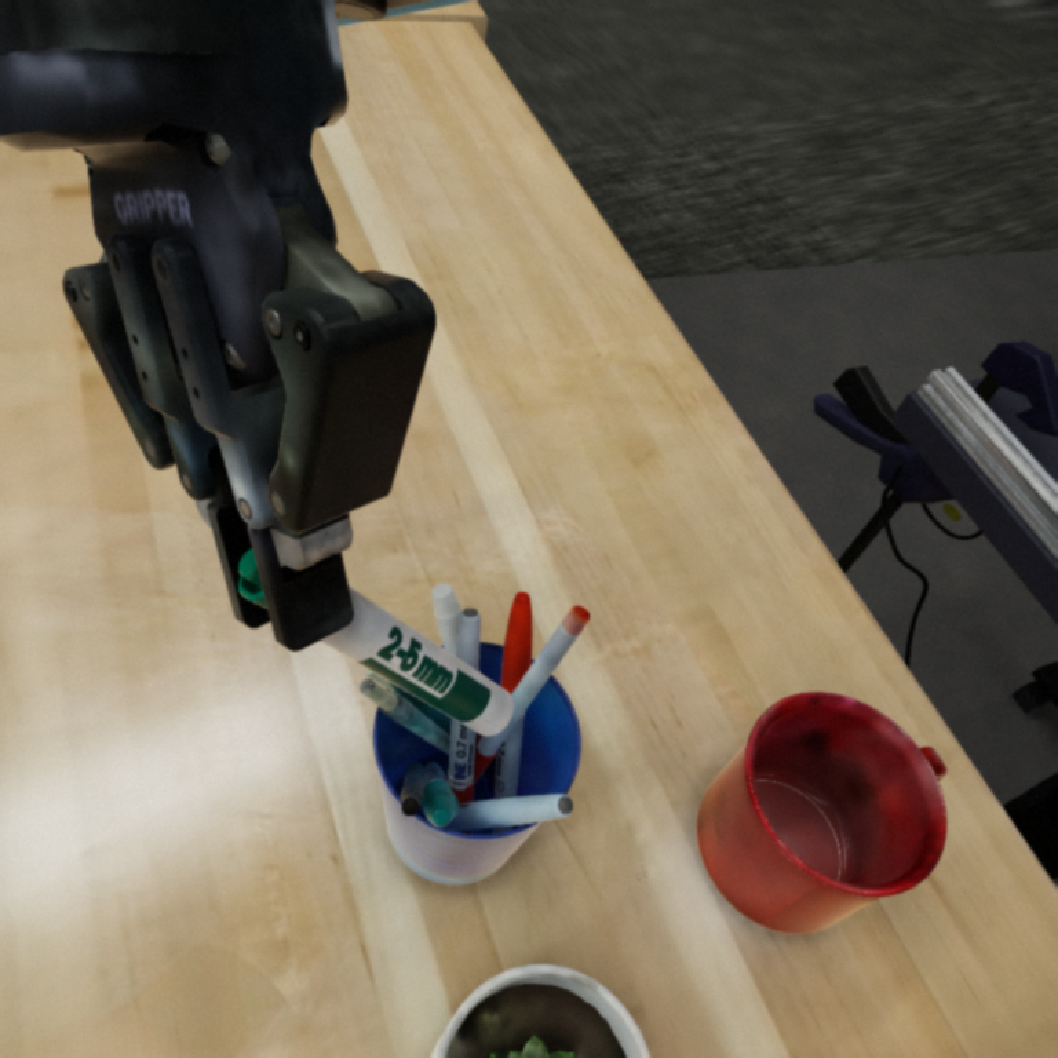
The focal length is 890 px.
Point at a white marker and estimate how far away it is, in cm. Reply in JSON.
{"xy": [418, 677], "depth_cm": 27.8}
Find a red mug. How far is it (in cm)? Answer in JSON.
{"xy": [801, 842], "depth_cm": 43.5}
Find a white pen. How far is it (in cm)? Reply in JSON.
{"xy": [575, 620], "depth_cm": 32.0}
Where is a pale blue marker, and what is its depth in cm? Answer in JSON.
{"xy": [503, 807], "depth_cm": 32.2}
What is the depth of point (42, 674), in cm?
42.3
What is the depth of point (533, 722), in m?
0.390
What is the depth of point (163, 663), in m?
0.437
